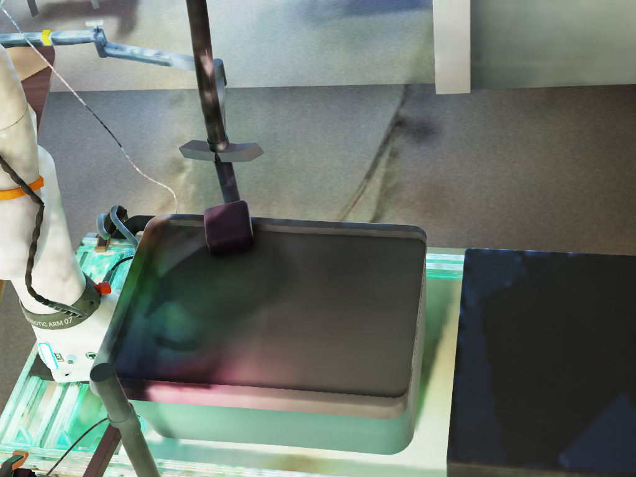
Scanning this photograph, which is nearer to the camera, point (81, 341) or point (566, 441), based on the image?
point (566, 441)

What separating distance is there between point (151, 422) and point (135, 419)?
170mm

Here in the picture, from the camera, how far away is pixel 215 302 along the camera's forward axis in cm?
155.2

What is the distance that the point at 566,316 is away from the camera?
1579 mm

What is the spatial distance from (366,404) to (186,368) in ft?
0.94

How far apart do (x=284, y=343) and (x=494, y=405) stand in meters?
0.34

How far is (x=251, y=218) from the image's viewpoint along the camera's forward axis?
1.66 m

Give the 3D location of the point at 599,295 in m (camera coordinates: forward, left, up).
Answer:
(1.601, -0.467, -0.094)

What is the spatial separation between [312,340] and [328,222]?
24.5 centimetres

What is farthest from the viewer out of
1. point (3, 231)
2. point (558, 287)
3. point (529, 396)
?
point (558, 287)

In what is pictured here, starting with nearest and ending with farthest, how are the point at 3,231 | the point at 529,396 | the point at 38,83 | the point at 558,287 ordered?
the point at 3,231, the point at 529,396, the point at 558,287, the point at 38,83

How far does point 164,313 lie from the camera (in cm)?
154.9

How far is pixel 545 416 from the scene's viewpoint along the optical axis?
4.775 feet

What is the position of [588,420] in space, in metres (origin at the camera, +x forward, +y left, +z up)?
(1.442, -0.404, -0.272)

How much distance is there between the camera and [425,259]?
156.8 cm

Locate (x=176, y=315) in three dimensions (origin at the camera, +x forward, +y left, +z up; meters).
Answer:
(1.543, 0.226, -0.124)

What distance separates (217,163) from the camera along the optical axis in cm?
170.4

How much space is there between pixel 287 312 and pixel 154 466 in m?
0.31

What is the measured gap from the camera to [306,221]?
1643 millimetres

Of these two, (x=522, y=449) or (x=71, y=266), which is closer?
(x=522, y=449)

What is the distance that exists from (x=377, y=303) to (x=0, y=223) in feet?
1.89

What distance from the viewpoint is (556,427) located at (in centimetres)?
144.0

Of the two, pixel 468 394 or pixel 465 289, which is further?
pixel 465 289
